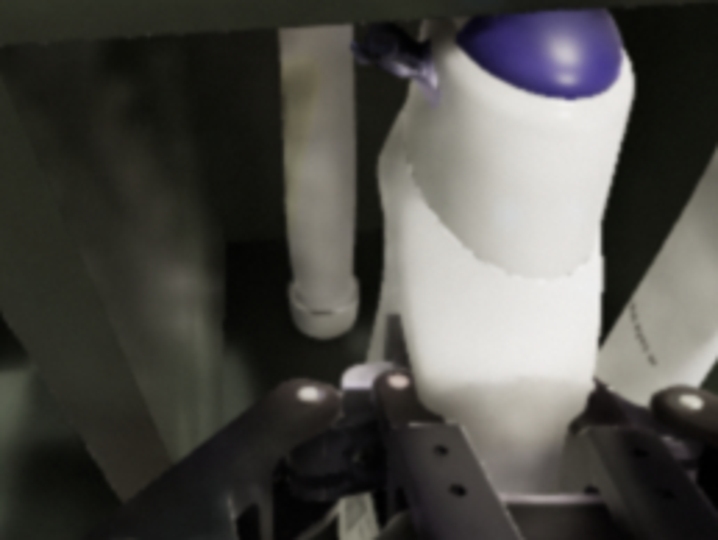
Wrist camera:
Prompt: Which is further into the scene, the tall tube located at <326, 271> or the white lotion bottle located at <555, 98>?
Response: the tall tube

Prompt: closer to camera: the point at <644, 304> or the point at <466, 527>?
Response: the point at <466, 527>

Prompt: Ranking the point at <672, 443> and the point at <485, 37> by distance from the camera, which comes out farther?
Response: the point at <672, 443>

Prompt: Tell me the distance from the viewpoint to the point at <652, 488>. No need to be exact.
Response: 9cm

